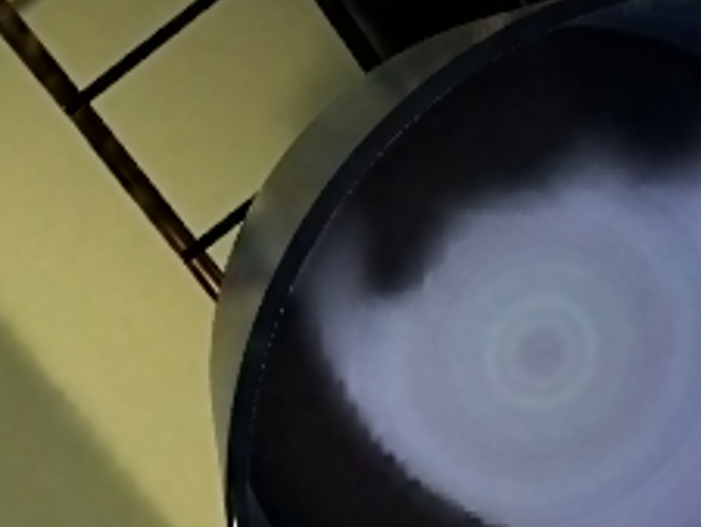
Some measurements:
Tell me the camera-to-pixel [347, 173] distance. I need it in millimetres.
125 mm
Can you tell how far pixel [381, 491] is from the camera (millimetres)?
183 mm
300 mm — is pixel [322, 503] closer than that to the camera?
yes
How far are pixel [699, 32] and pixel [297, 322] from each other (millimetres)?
66 mm
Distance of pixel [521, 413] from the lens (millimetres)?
186 mm
